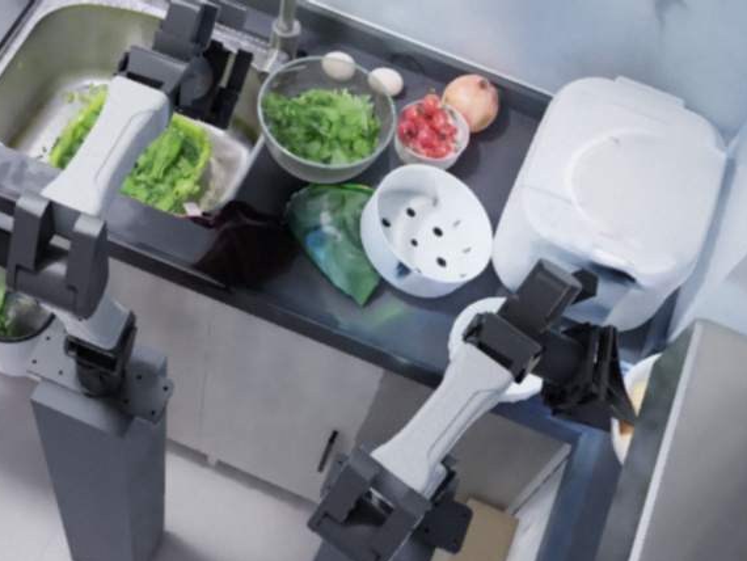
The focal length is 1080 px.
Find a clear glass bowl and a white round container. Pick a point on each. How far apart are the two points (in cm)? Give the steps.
Clear glass bowl: pixel (291, 83), depth ~ 166.1 cm
White round container: pixel (475, 245), depth ~ 161.4 cm
Gap across the image ~ 37.3 cm
Depth gap = 166.1 - 161.4 = 4.7 cm
Total distance = sqrt(gap across the image**2 + depth gap**2) = sqrt(37.3**2 + 4.7**2) = 37.6 cm
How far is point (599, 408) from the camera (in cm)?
124.6
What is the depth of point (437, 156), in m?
1.648
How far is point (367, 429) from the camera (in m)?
1.813
